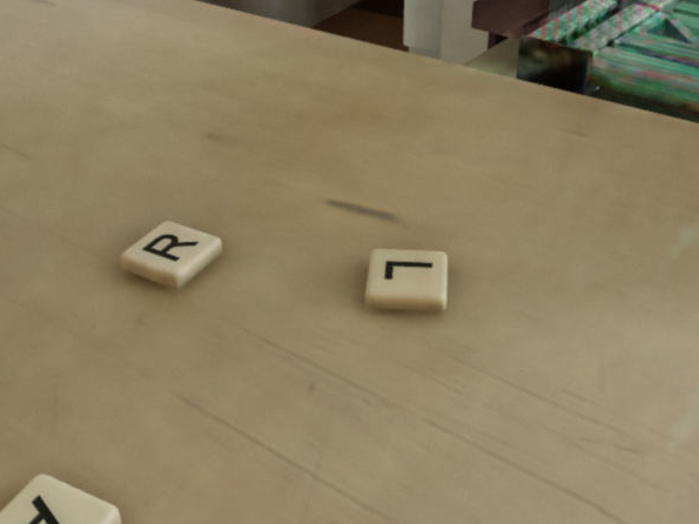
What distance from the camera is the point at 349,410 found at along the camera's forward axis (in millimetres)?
164

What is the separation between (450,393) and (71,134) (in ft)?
0.544

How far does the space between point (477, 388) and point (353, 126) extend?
12.4 centimetres

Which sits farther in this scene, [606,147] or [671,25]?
[671,25]

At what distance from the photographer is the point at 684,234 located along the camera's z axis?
21.2 centimetres

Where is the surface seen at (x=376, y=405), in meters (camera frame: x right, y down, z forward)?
(0.006, 0.030, 0.165)

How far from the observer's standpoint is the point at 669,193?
0.229 metres

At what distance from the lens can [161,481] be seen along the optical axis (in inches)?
5.94

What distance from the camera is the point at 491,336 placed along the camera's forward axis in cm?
18.1

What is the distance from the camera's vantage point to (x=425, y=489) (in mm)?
148

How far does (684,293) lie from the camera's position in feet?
0.632

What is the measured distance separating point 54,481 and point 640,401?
0.377ft

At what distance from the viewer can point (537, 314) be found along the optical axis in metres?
0.187

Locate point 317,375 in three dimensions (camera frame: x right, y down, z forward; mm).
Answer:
(-7, 24, 173)

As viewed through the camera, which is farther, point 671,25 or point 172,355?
point 671,25

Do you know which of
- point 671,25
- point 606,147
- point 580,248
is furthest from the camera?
point 671,25

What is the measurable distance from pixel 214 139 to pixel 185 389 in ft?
0.373

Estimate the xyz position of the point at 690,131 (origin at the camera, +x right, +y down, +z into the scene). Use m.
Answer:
(0.110, -0.042, 0.259)

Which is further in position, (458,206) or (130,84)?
(130,84)

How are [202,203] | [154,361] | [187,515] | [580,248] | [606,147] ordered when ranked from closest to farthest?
1. [187,515]
2. [154,361]
3. [580,248]
4. [202,203]
5. [606,147]

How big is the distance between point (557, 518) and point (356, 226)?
0.329 feet

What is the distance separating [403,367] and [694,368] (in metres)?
0.062

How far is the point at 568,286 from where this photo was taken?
0.642 ft
